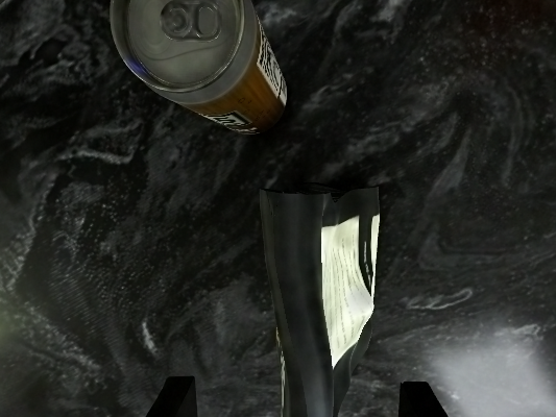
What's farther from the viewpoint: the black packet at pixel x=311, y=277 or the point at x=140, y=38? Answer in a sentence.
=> Measured from the camera, the farther of the black packet at pixel x=311, y=277 and the point at x=140, y=38 is the point at x=140, y=38.
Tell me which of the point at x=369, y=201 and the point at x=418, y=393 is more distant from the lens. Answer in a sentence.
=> Between the point at x=369, y=201 and the point at x=418, y=393, the object deeper in the scene is the point at x=369, y=201.
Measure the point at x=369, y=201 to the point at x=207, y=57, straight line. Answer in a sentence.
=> The Euclidean distance from the point at x=369, y=201 to the point at x=207, y=57 measures 11.7 centimeters.
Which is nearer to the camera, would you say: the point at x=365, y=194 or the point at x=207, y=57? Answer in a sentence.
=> In the comparison between the point at x=365, y=194 and the point at x=207, y=57, the closer to the camera is the point at x=207, y=57.
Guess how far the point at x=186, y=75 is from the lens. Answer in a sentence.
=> In camera coordinates, the point at x=186, y=75 has a depth of 10.6 centimeters.
